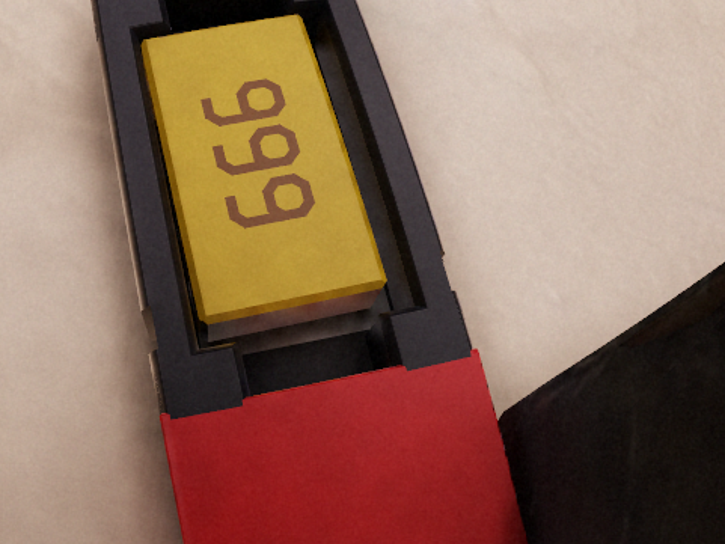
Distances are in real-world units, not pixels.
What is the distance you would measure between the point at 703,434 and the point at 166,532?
62mm

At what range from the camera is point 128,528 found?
87 millimetres

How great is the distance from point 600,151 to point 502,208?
0.069ft

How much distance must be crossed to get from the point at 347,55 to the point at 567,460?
5.7 cm

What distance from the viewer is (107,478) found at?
0.089 metres

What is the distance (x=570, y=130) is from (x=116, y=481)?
8.4 centimetres

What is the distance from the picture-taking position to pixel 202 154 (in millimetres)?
91

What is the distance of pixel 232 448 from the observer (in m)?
0.079

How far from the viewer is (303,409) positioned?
0.267 feet

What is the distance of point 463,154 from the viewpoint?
0.113 m

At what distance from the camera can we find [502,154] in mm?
114

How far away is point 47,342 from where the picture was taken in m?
0.093

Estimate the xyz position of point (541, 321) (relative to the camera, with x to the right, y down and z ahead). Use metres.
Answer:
(0.025, 0.007, 0.106)

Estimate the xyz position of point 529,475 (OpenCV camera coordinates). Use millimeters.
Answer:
(19, 22, 83)
